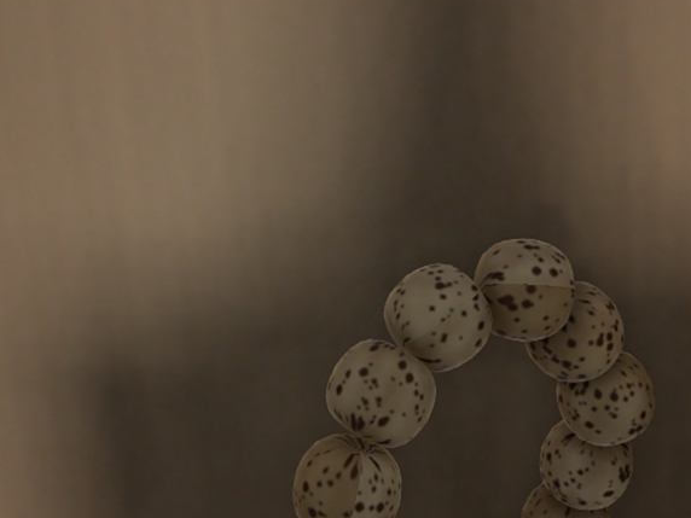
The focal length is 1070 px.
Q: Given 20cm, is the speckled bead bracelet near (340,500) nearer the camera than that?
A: Yes
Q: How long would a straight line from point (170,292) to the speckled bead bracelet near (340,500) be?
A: 5.2cm
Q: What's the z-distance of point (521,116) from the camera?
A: 13.4cm
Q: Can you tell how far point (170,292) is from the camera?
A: 13.7cm
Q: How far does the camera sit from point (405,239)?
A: 13.7cm
